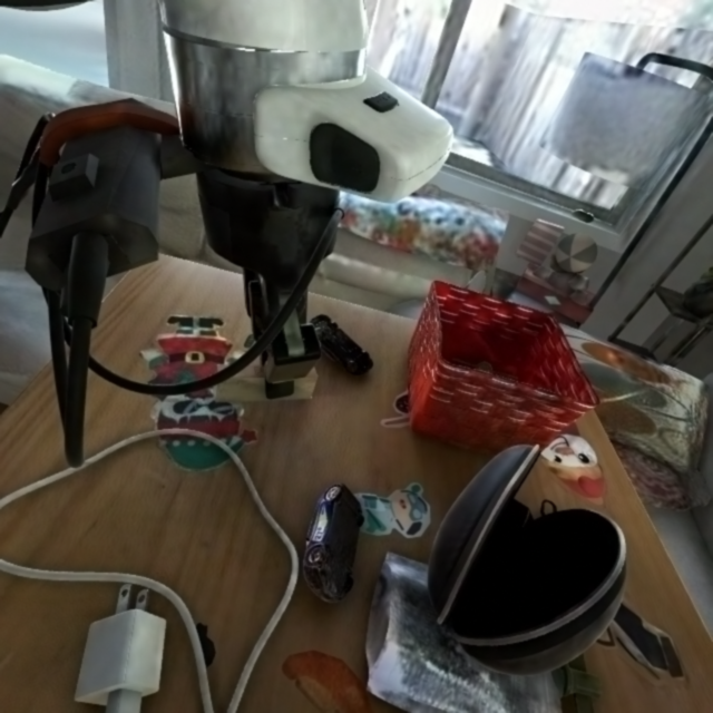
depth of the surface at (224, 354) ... 387 millimetres
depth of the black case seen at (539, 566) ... 295 millimetres
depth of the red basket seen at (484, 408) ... 349 millimetres
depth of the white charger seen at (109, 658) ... 188 millimetres
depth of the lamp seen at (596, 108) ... 1194 millimetres
